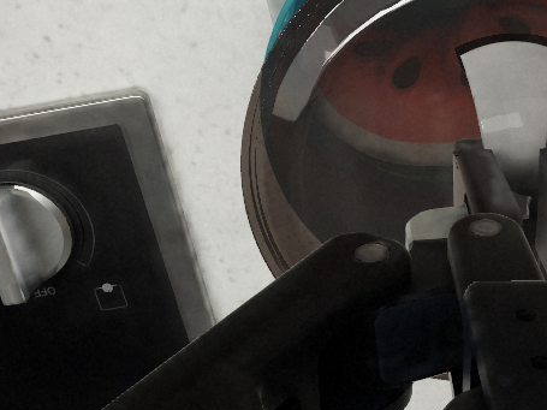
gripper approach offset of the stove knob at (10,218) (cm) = 11
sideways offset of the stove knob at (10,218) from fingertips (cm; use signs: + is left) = 15
